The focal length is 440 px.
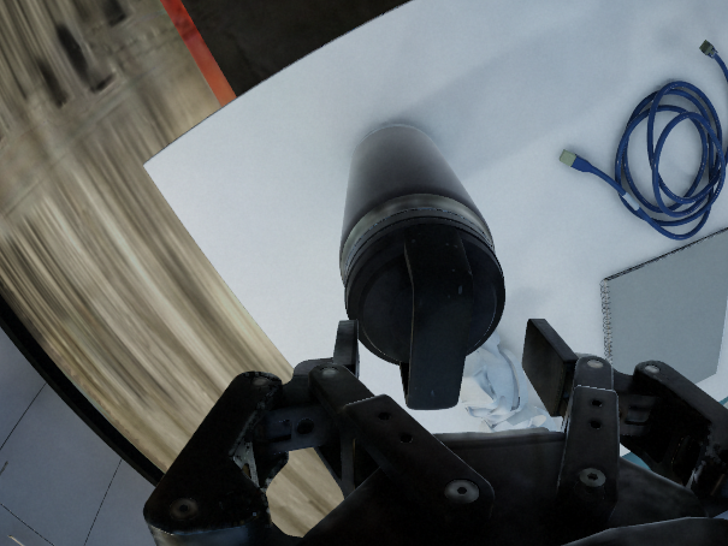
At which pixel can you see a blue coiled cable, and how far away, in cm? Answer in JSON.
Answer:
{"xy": [634, 207], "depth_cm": 39.6}

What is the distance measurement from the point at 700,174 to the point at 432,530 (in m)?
0.512

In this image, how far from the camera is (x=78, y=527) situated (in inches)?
48.43

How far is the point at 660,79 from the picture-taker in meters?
0.352

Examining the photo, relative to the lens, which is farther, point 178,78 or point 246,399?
point 178,78

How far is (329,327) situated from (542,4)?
1.314 ft

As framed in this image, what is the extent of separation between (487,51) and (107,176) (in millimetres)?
1168

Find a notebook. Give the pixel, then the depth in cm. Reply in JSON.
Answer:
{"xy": [660, 321], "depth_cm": 48.7}

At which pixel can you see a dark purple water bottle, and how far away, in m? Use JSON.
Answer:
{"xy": [396, 165], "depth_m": 0.258}

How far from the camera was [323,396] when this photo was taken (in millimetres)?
108

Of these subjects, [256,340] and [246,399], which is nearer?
[246,399]

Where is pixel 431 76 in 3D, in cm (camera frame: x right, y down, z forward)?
(6.0, -17.4, 36.5)

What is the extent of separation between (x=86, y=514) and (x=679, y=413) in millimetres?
1879

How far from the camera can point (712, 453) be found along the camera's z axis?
73 millimetres

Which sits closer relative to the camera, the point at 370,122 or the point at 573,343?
the point at 370,122

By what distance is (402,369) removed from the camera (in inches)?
8.07

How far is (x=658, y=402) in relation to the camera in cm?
11.1

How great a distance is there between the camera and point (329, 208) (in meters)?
0.427

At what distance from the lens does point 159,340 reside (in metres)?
1.420

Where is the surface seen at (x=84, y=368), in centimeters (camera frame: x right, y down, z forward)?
(-111.1, 39.0, 150.5)
